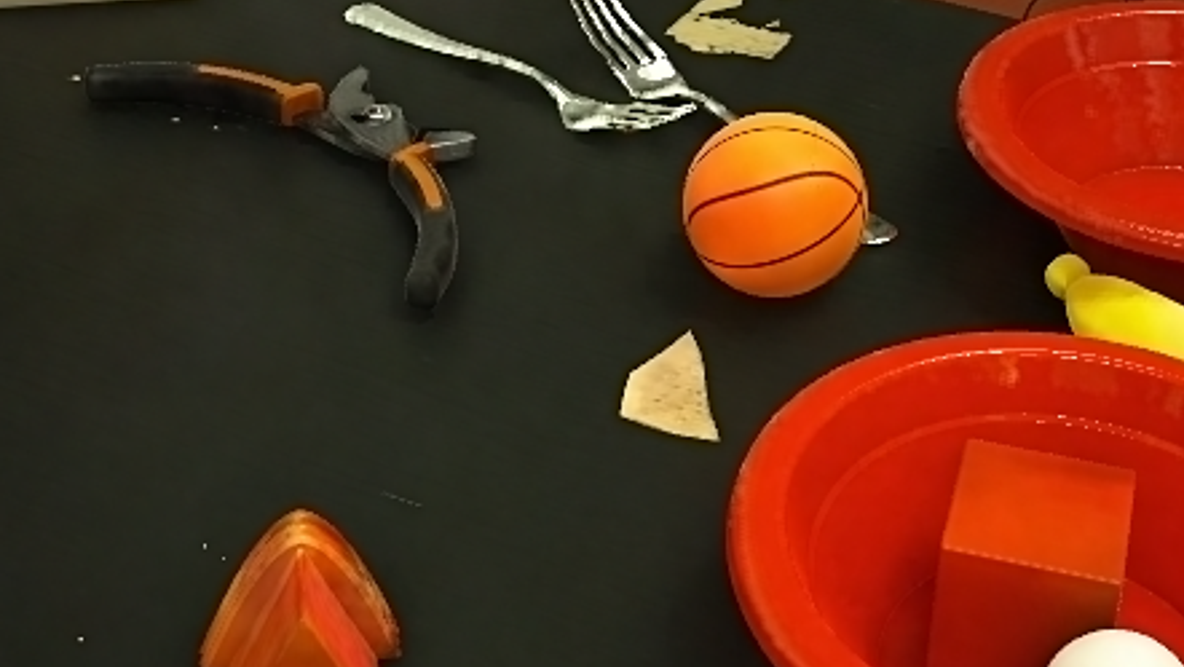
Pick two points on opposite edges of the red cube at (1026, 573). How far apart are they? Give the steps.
Physical size ≈ 4.6 cm
Edge pixels: (940, 557), (1122, 592)
Size in pixels = √((1122 − 940)² + (592 − 557)²) = 185 px
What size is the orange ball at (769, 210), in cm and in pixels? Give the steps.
Physical size ≈ 6.1 cm
Edge pixels: (710, 270), (840, 139)
Size in pixels = √((840 − 710)² + (270 − 139)²) = 185 px
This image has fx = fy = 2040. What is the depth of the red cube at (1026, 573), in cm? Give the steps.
Distance from the camera = focal length × physical size / size in pixels = 2040 × 4.6 / 185 = 50.7 cm
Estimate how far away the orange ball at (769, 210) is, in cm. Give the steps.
Distance from the camera = focal length × physical size / size in pixels = 2040 × 6.1 / 185 = 67.3 cm
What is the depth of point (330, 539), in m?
0.523
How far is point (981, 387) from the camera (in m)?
0.581
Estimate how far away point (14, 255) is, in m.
0.697
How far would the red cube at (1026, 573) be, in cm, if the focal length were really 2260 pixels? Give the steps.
Distance from the camera = focal length × physical size / size in pixels = 2260 × 4.6 / 185 = 56.2 cm
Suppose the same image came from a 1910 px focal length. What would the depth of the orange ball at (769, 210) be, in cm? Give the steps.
Distance from the camera = focal length × physical size / size in pixels = 1910 × 6.1 / 185 = 63.0 cm
